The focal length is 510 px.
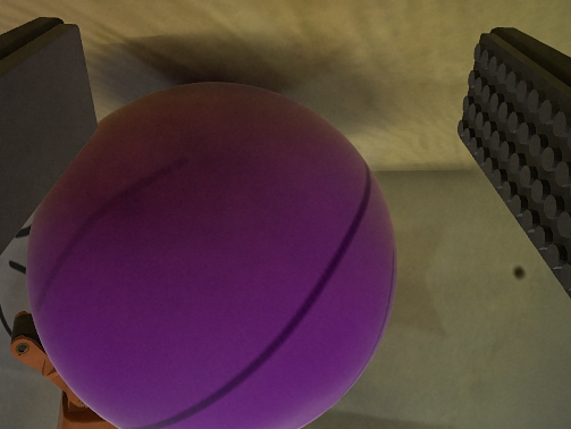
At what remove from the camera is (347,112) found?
0.222 metres

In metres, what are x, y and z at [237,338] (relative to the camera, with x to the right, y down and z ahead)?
(-0.012, 0.032, 0.130)

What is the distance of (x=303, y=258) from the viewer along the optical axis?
0.134m

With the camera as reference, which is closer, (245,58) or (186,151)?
(186,151)

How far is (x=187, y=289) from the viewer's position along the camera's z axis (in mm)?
127

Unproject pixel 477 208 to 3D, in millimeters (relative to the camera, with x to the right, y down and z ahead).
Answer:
(131, -4, 349)

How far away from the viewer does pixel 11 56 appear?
7.3cm

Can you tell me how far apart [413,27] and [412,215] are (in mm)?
238

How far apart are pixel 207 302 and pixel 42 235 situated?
0.056 m

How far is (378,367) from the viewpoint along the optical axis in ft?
1.108

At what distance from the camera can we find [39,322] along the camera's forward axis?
151mm

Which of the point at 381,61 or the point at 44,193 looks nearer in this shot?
the point at 44,193

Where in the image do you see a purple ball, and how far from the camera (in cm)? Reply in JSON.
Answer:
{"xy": [187, 245], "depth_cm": 12.8}

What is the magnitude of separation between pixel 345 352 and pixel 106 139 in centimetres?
9.3

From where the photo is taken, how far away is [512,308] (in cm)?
32.3

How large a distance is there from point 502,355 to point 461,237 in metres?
0.079

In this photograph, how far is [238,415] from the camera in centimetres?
14.1

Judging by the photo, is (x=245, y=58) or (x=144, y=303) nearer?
(x=144, y=303)
